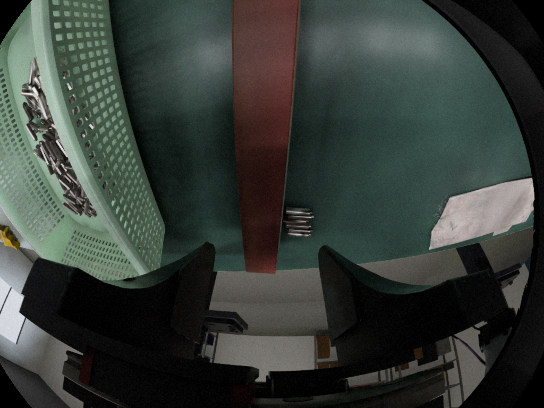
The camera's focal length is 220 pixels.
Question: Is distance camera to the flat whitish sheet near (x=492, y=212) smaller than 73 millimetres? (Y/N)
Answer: N

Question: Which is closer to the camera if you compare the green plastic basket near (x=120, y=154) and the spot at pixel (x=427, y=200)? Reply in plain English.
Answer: Comparing the green plastic basket near (x=120, y=154) and the spot at pixel (x=427, y=200), the smaller distance from the camera belongs to the green plastic basket near (x=120, y=154).

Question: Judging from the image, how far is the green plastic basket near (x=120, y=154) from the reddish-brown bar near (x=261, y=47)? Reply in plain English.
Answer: The distance of the green plastic basket near (x=120, y=154) from the reddish-brown bar near (x=261, y=47) is about 104 millimetres.

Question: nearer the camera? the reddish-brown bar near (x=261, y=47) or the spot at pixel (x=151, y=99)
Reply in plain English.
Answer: Weighing the reddish-brown bar near (x=261, y=47) against the spot at pixel (x=151, y=99) for camera distance, the nearer is the reddish-brown bar near (x=261, y=47).

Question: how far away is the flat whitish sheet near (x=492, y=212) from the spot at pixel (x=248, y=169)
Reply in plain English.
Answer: A string stretched from the spot at pixel (x=248, y=169) to the flat whitish sheet near (x=492, y=212) would measure 271 millimetres.

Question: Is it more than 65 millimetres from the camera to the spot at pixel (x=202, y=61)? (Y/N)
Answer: Y

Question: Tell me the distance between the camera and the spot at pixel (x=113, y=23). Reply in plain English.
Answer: From where the picture was taken, the spot at pixel (x=113, y=23) is about 76 millimetres away.

